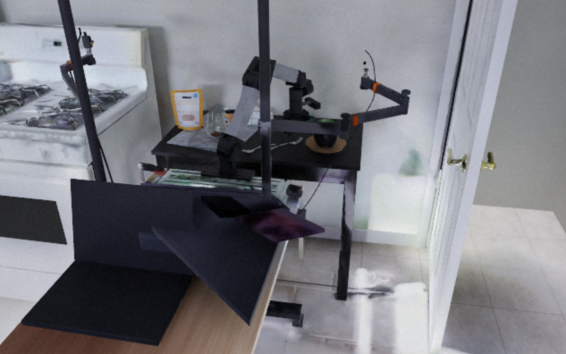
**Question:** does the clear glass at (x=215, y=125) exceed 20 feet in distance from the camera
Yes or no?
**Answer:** No.

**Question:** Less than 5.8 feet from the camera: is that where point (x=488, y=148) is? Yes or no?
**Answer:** No.

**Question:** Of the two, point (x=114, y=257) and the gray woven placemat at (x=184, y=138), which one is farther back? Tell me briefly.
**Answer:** The gray woven placemat at (x=184, y=138), by depth.

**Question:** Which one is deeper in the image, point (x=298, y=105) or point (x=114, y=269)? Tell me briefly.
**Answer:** Farther: point (x=298, y=105)

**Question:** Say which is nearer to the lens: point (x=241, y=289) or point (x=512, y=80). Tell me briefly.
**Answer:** It looks like point (x=241, y=289) is nearer.

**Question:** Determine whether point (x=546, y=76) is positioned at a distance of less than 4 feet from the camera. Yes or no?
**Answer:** No.

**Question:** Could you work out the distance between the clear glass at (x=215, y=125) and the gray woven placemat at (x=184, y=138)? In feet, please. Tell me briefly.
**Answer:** Around 0.6 feet.

